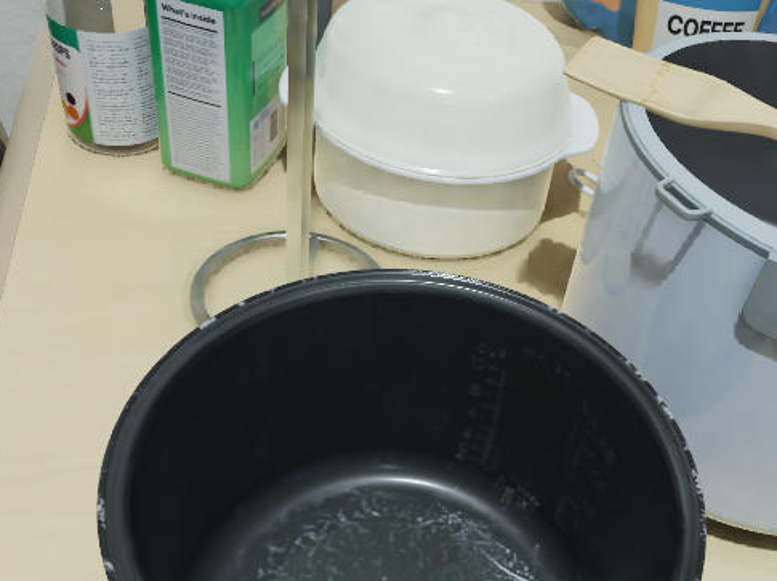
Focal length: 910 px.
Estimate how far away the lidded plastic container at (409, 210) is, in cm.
68.9
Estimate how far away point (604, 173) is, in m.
0.508
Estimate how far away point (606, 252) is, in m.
0.503
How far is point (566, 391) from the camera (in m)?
0.456
